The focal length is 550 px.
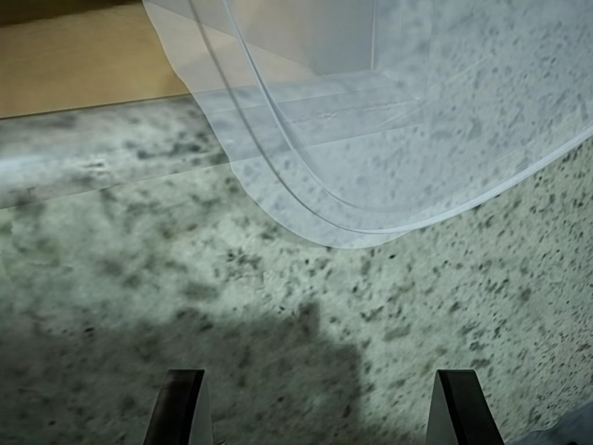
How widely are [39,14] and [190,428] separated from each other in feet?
2.023

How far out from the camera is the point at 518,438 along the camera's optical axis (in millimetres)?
364

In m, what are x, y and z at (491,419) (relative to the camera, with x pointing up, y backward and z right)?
(-0.032, -0.090, 0.032)

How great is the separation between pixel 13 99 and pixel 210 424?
24.5cm

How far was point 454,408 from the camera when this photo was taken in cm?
9.2

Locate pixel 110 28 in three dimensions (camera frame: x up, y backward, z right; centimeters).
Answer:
(17.2, -49.2, -16.5)

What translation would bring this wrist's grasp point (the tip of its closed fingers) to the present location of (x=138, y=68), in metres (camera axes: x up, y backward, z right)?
(0.130, -0.236, -0.103)

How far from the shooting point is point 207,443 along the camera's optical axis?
10.4cm

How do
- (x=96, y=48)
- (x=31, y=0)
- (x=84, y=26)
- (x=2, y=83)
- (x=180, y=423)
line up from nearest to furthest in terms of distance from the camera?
(x=180, y=423)
(x=2, y=83)
(x=96, y=48)
(x=84, y=26)
(x=31, y=0)

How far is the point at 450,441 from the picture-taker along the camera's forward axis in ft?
0.298

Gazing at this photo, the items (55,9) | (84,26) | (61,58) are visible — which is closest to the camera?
(61,58)

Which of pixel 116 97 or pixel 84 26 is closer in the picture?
pixel 116 97

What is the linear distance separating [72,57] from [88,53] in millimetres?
16

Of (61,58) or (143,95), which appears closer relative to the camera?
(143,95)

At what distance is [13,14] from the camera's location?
0.591 metres

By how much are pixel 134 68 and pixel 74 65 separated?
1.74 inches

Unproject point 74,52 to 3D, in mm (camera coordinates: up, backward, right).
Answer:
(122, -397, -159)

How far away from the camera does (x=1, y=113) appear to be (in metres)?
0.267

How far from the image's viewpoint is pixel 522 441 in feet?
1.197

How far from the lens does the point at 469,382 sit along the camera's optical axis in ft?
0.321

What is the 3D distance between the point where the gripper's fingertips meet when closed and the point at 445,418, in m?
0.026

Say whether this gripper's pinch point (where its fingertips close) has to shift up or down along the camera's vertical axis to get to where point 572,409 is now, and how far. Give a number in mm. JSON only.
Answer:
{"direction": "down", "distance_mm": 94}

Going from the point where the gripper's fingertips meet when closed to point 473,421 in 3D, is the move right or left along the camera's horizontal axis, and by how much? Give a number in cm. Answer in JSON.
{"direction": "right", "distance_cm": 2.4}

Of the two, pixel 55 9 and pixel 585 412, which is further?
pixel 55 9

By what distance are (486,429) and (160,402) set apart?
5.3cm

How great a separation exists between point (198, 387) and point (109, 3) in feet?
2.190

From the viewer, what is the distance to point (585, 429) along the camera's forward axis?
1.319 feet
